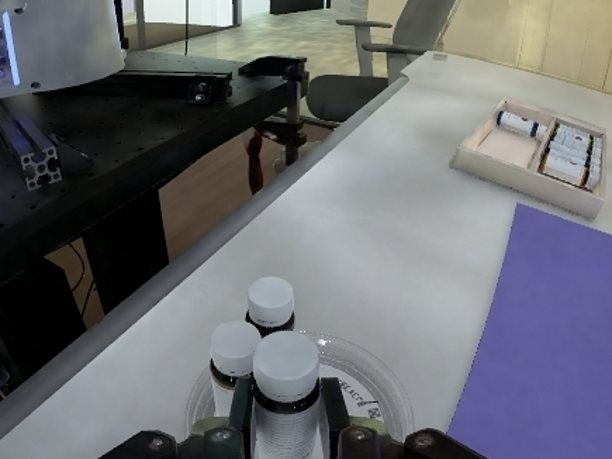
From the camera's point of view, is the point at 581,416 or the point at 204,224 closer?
the point at 581,416

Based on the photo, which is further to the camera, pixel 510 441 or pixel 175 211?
pixel 175 211

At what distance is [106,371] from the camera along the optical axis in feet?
0.80

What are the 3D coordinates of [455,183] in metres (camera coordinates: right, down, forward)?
(0.164, -0.048, 0.466)

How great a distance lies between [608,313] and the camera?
0.985ft

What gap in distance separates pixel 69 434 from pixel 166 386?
6.5 centimetres

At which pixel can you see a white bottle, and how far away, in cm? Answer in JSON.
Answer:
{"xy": [297, 427], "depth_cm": 14.6}

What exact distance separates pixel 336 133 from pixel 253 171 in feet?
0.50

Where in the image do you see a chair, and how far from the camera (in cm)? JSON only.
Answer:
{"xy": [424, 19], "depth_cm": 164.5}

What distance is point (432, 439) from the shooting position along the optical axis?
11.5 centimetres

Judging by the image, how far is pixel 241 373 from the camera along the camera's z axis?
17.6 centimetres

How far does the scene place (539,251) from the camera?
366 millimetres

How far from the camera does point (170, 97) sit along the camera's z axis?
49.3 cm

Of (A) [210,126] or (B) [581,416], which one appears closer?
(B) [581,416]

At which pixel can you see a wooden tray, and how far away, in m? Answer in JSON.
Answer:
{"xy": [487, 141], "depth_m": 0.567}

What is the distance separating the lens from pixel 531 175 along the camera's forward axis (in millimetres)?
437

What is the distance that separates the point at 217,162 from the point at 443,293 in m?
1.81

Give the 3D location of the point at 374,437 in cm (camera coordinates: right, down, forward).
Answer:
(2.0, 6.0, 11.8)

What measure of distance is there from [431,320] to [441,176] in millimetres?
224

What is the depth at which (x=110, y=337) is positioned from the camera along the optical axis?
268mm
